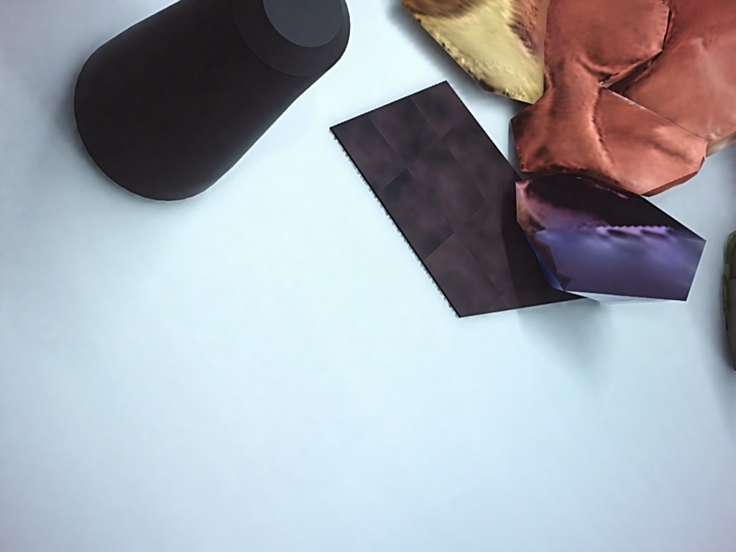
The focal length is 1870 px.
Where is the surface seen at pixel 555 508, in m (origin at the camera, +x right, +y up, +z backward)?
(0.103, -0.127, -1.025)

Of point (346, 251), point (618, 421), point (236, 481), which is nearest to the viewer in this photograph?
point (236, 481)

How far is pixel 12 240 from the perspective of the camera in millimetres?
900

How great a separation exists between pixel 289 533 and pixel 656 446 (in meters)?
0.247

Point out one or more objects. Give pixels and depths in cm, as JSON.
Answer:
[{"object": "dark flat sheet", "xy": [481, 244], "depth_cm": 104.1}, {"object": "purple packet", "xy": [617, 236], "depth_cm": 103.3}, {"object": "dark flask", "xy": [230, 54], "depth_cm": 82.6}]

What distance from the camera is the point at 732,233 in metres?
1.141

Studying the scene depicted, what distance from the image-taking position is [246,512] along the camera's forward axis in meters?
0.928

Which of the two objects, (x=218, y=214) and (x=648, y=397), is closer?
(x=218, y=214)

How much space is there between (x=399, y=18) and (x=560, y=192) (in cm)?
13.4

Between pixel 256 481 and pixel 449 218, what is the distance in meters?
0.195

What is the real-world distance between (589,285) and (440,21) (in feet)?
0.558

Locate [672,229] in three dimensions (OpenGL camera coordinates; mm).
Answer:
(168, 26, -1036)

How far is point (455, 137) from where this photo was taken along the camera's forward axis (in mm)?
1050

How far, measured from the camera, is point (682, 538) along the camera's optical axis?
1.065 metres

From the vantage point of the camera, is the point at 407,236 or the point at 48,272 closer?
the point at 48,272

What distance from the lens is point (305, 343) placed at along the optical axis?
0.969 meters

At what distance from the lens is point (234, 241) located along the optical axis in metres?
0.963

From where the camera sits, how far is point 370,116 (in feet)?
3.359
